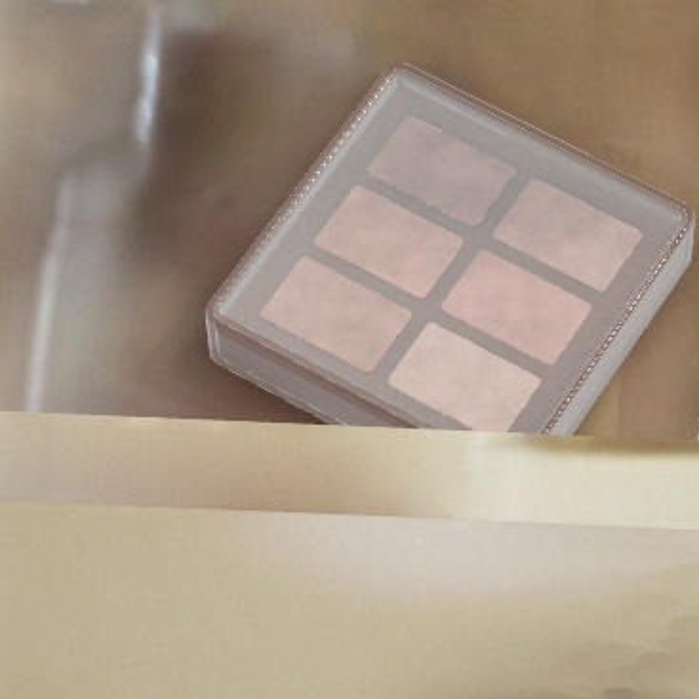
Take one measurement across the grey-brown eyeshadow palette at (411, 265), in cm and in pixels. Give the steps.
Physical span: about 5.9 cm
Opposite edges: (284, 202), (616, 367)
Apparent span = sqrt((616 - 284)^2 + (367 - 202)^2) = 371 px
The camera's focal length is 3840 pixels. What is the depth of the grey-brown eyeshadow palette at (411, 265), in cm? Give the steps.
Distance from the camera = focal length * physical span / apparent span = 3840 * 5.9 / 371 = 61.1 cm
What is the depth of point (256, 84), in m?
0.63
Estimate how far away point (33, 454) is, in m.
0.50
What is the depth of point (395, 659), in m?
0.54
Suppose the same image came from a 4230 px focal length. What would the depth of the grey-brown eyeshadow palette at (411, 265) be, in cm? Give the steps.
Distance from the camera = focal length * physical span / apparent span = 4230 * 5.9 / 371 = 67.3 cm
